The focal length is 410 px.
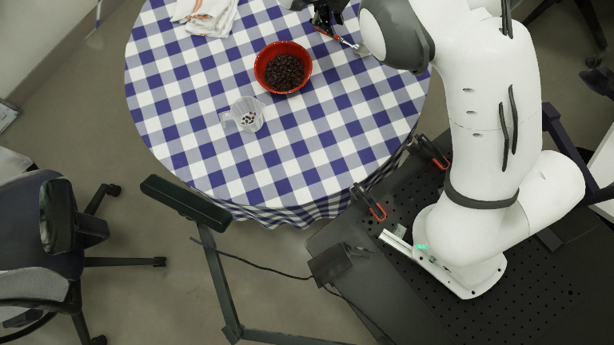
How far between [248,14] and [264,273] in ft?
3.483

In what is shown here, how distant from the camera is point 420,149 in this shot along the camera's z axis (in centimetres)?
108.3

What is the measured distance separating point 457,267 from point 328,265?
0.404 m

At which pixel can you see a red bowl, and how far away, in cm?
[274, 49], 118.9 cm

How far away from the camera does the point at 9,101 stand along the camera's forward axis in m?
1.985

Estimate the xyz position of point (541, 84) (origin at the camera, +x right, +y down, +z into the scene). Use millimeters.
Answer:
(1097, -413, 1938)

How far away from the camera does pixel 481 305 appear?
37.46 inches

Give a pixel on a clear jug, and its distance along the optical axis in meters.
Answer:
(247,103), 1.138 meters

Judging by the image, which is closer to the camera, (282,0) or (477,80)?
(477,80)

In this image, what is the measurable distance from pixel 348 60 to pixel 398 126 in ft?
0.810

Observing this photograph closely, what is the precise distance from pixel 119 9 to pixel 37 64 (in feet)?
1.613

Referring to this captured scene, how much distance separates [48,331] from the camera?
1784 millimetres

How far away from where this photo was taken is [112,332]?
1768mm

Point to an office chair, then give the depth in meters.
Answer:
(33, 200), 1.433 meters

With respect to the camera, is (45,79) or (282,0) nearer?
(282,0)

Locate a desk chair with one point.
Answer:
(586, 5)

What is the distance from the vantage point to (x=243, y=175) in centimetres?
114.0

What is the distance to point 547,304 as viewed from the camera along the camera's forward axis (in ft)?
3.099

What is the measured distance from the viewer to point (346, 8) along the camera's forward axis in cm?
125.4

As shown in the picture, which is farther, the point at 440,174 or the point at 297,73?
the point at 297,73

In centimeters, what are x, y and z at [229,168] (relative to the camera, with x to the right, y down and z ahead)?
(-21.6, -1.0, 114.6)
